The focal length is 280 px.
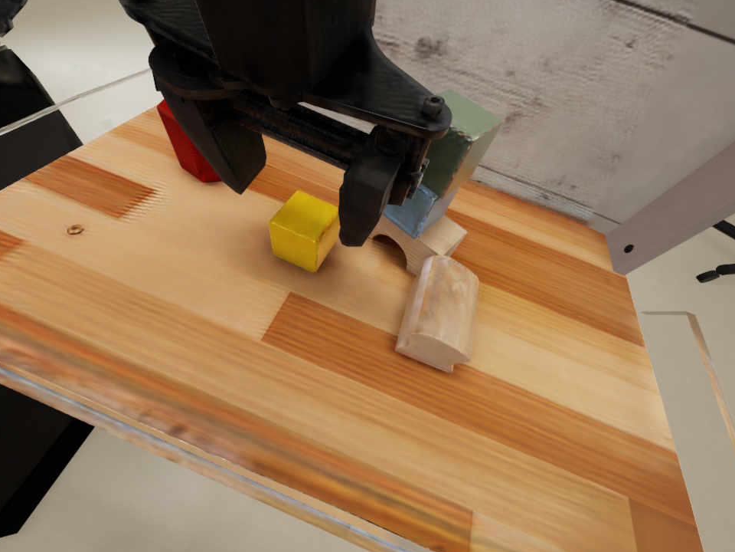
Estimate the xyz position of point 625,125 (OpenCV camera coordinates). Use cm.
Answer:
(16.8, -9.9, 18.7)

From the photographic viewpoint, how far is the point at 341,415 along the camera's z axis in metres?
0.126

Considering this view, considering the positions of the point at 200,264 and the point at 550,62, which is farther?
the point at 550,62

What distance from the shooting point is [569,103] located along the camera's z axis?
0.189 metres

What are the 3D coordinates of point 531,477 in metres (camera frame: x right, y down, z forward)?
(0.075, 0.093, 0.129)

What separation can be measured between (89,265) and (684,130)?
35.4 cm

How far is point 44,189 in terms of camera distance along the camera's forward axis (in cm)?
15.8

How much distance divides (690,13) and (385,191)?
0.202m

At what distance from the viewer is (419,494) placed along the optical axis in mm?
116

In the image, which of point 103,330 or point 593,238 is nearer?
point 103,330

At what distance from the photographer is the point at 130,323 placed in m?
0.129

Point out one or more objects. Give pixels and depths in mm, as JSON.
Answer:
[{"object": "yellow block", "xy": [304, 242], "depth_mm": 144}, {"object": "plain wooden block", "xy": [445, 284], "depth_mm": 140}]

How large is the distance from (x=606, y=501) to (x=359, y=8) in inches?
8.54

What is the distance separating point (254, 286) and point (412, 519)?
0.129 meters

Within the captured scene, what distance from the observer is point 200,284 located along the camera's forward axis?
0.480 feet

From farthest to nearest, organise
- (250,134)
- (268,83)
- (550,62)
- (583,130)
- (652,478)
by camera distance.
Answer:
(583,130), (550,62), (652,478), (250,134), (268,83)

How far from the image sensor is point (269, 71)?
7.0 cm

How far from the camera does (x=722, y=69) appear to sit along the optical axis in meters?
0.156
